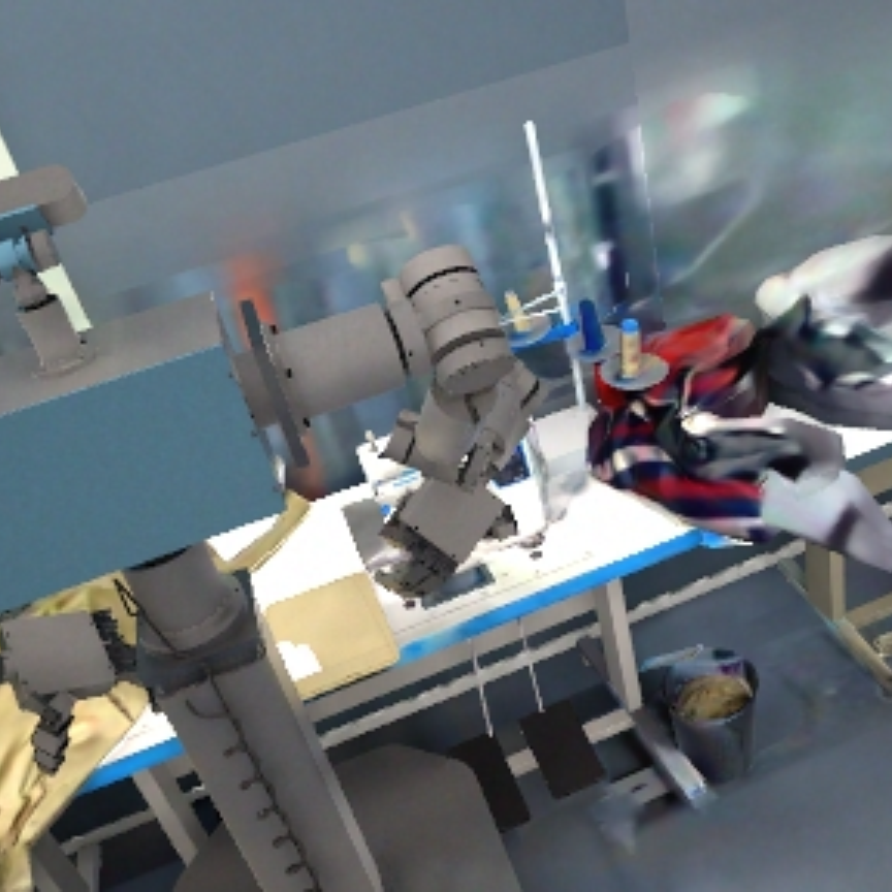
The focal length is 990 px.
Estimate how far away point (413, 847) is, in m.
1.695
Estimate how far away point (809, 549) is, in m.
2.385
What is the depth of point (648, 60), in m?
1.934
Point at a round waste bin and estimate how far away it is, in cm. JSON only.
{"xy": [713, 747], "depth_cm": 207.9}
